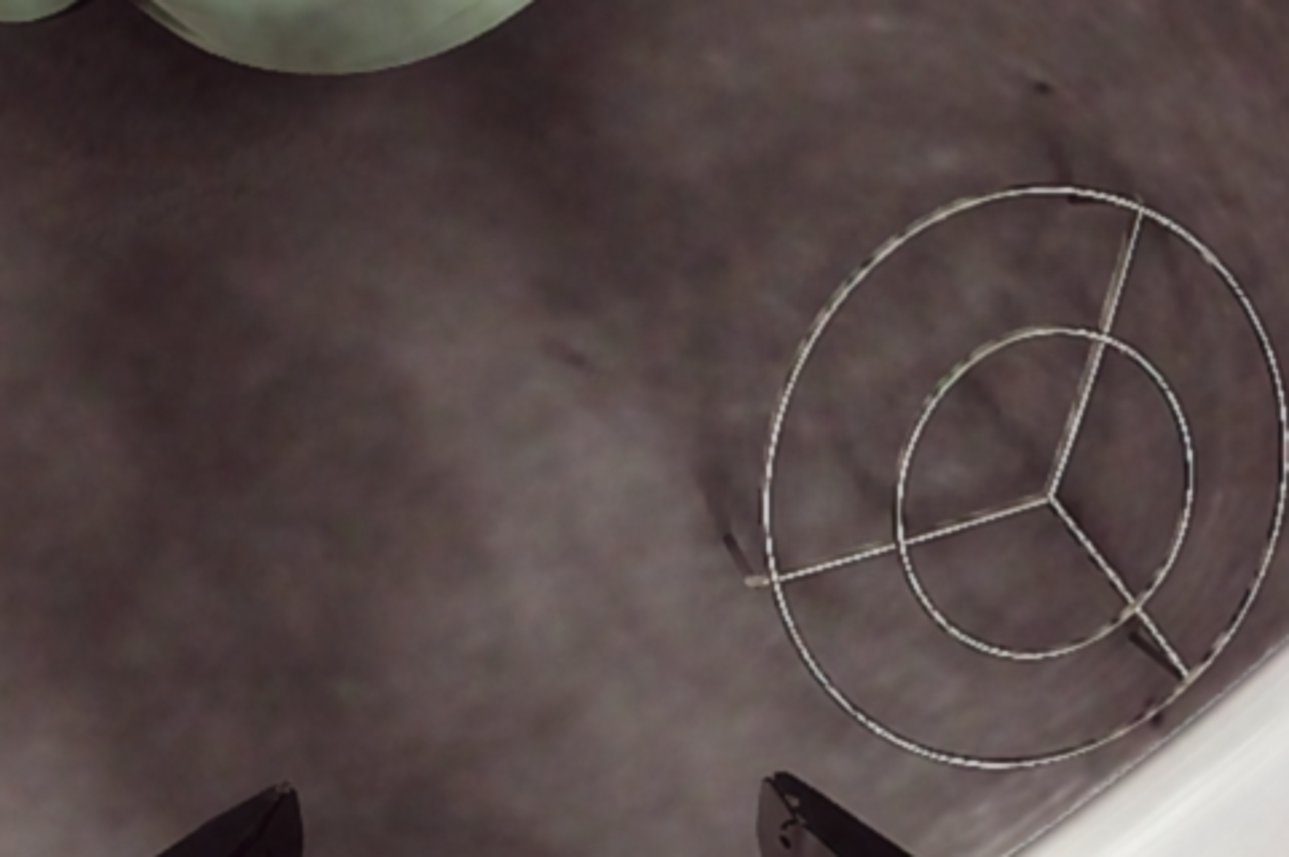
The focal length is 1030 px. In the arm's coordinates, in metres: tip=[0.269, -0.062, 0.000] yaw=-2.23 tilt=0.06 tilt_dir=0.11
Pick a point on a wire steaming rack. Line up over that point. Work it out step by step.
Wire steaming rack: at (899, 539)
Going straight down, the gripper lands at: (550, 599)
Gap right in the picture ≈ 0.062 m
Gap up in the picture ≈ 0.021 m
Picture right, in the arm's axes = (cos(yaw), sin(yaw)) = (cos(-2.23), sin(-2.23)) = (-0.612, -0.790)
Picture up, in the arm's axes = (-sin(yaw), cos(yaw)) = (0.790, -0.612)
Move = gap right * picture right + gap up * picture up = 0.062 * (-0.612, -0.790) + 0.021 * (0.790, -0.612) = (-0.021, -0.062) m
Goal = tip + move = (0.269, -0.062) + (-0.021, -0.062) = (0.248, -0.124) m
Length of the move = sqrt((-0.021)^2 + (-0.062)^2) = 0.065 m
Lined up before moving (within 0.02 m)? 0.065 >= 0.02, so no
